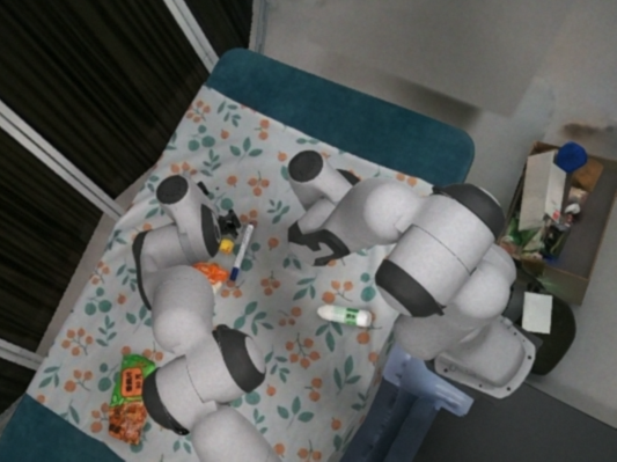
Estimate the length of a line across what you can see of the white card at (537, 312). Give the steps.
True span ≈ 10.6 cm
Endpoints: (535, 332), (539, 294)
Span in the image = √((539 − 535)² + (332 − 294)²) = 38 px
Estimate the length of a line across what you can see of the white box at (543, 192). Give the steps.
True span ≈ 10.0 cm
Endpoints: (523, 189), (562, 195)
Span in the image = √((562 − 523)² + (195 − 189)²) = 39 px
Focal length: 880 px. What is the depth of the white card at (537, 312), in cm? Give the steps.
Depth = focal length × true span ÷ span in the image = 880 × 10.6 ÷ 38 = 245.5 cm
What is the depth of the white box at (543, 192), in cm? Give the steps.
Depth = focal length × true span ÷ span in the image = 880 × 10.0 ÷ 39 = 225.6 cm
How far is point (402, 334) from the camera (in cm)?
156.4
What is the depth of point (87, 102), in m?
2.36
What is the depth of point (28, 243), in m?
2.47
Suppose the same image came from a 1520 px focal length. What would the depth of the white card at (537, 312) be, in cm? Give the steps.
Depth = focal length × true span ÷ span in the image = 1520 × 10.6 ÷ 38 = 424.0 cm
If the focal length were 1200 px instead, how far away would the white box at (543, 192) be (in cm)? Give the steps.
Depth = focal length × true span ÷ span in the image = 1200 × 10.0 ÷ 39 = 307.7 cm
